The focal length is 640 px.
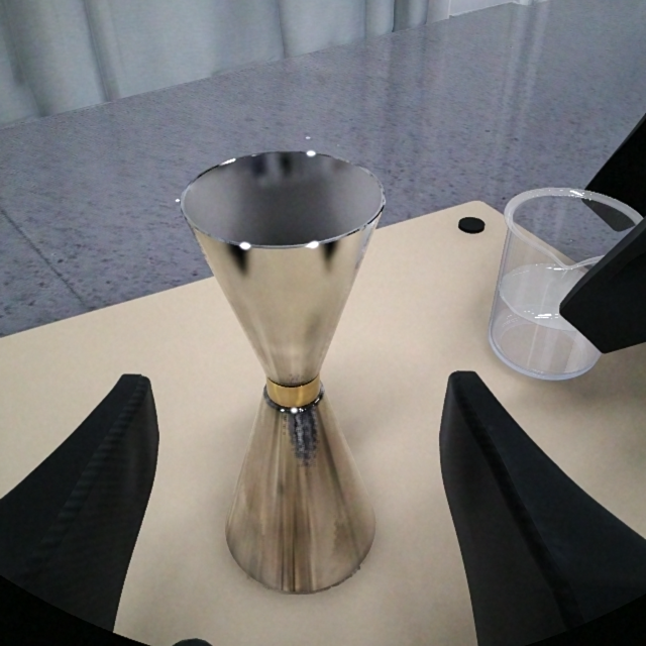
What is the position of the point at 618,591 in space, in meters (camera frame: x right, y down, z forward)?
(0.035, 0.032, 0.076)

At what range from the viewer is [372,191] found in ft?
0.45

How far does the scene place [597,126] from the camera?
19.51 inches

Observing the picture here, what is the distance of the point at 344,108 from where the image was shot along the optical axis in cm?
52.6

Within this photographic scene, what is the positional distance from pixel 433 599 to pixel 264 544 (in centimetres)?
5.1

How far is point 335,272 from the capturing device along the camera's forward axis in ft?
0.41

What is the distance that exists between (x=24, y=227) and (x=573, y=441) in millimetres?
320

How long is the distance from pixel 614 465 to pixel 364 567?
0.312ft

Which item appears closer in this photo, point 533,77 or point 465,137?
point 465,137

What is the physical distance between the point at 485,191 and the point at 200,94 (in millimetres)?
276

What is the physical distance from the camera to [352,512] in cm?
18.2

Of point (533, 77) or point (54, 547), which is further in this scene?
point (533, 77)

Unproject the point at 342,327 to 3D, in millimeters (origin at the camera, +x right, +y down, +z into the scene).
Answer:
(9, 2, 280)

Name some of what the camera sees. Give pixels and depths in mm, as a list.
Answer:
- silver metal jigger (282, 253): 115 mm

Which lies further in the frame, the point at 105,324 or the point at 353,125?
the point at 353,125

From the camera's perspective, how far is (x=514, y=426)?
0.12 m

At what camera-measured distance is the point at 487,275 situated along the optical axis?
12.23 inches

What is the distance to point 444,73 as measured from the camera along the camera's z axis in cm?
59.4
